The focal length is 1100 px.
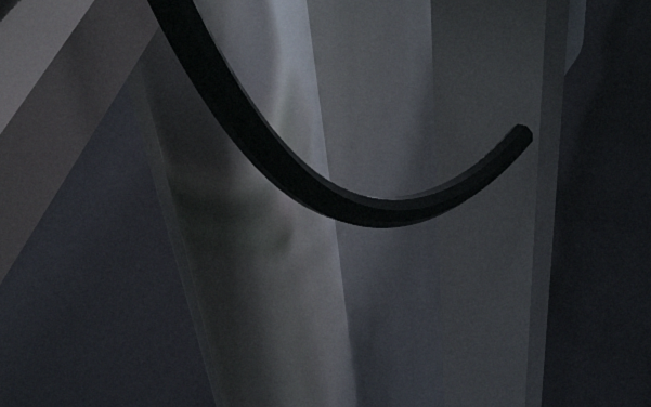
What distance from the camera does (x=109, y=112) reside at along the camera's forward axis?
1.41 m

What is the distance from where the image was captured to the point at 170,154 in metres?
0.30

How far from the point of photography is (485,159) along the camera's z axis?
30.0 cm

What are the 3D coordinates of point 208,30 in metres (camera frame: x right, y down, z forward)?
(-0.019, -0.028, 0.182)

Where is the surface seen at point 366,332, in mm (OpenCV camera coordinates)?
(23, 72, 618)

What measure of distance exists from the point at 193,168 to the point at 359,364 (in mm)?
332

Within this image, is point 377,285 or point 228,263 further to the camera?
point 377,285

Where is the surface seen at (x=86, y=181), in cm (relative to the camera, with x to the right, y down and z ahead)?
(-28.4, -2.6, 131.4)

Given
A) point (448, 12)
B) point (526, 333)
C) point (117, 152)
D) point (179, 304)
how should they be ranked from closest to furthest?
1. point (448, 12)
2. point (526, 333)
3. point (179, 304)
4. point (117, 152)

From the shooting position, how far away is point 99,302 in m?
1.17

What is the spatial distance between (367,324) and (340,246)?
0.10 m

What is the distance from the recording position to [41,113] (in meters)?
0.18

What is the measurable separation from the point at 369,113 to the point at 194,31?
368mm

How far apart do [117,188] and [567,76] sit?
56.8cm

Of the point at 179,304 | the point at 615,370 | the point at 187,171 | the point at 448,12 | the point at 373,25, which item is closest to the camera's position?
the point at 187,171

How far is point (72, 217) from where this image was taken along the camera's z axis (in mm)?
1272

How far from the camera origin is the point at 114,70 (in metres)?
0.20

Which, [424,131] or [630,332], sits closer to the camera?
[424,131]

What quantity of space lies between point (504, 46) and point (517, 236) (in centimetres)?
9.3

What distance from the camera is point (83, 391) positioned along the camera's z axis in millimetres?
1091

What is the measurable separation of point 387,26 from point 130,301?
0.70 m

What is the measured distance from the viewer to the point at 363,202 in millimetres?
234

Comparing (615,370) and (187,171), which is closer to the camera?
(187,171)
